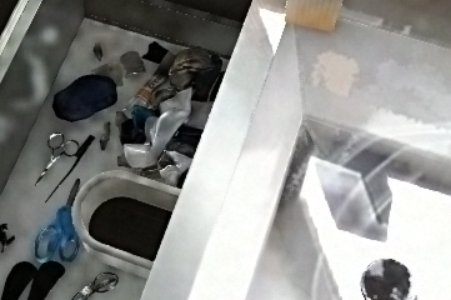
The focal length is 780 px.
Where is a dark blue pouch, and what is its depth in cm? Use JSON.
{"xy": [86, 100], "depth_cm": 120.9}
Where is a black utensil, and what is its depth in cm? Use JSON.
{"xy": [41, 286], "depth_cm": 111.2}
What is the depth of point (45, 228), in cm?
114.6
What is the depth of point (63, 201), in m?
1.175
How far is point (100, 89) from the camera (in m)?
1.216
